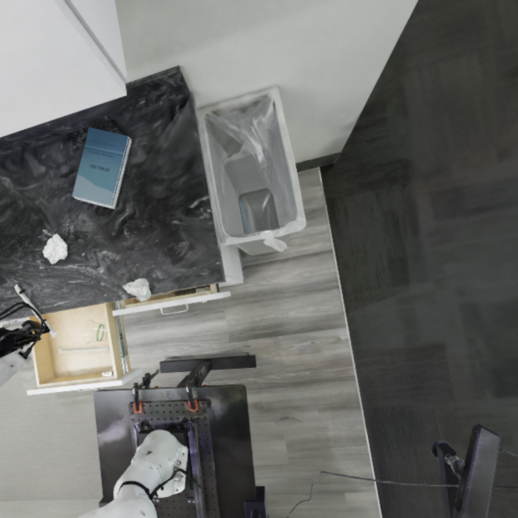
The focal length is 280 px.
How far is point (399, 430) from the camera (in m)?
1.55
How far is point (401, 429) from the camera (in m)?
1.55
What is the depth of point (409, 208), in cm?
153.0
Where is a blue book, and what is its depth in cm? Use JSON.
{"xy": [89, 181], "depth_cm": 91.3}
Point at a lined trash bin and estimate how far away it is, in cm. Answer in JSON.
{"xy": [248, 156], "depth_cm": 126.7}
